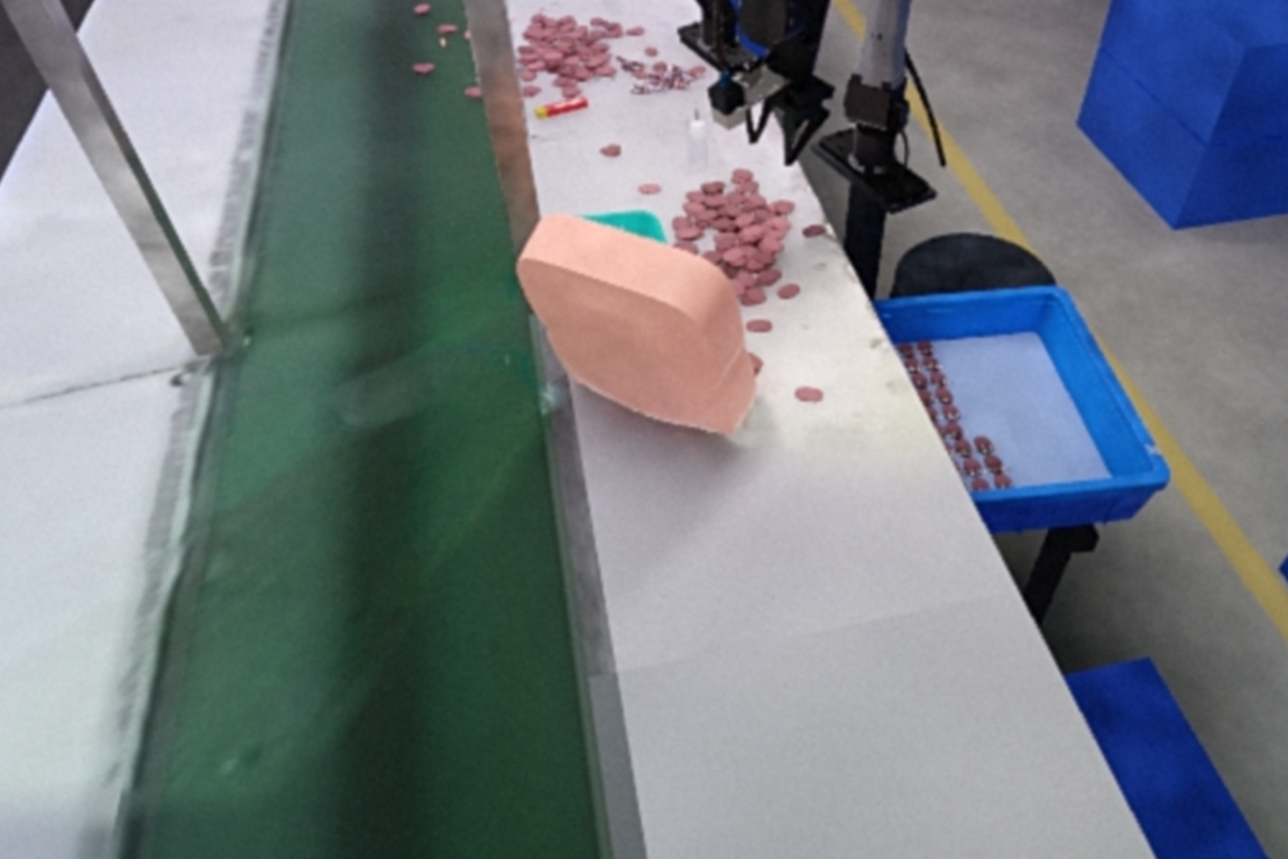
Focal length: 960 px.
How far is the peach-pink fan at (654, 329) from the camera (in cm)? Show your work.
True span ≈ 25.6 cm
Edges: (521, 285), (751, 361)
Apparent span = sqrt((751 - 521)^2 + (361 - 285)^2) = 242 px
Depth = focal length * true span / apparent span = 960 * 25.6 / 242 = 101.6 cm
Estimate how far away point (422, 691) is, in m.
0.889
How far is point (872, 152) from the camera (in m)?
1.422
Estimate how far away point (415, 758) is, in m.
0.845
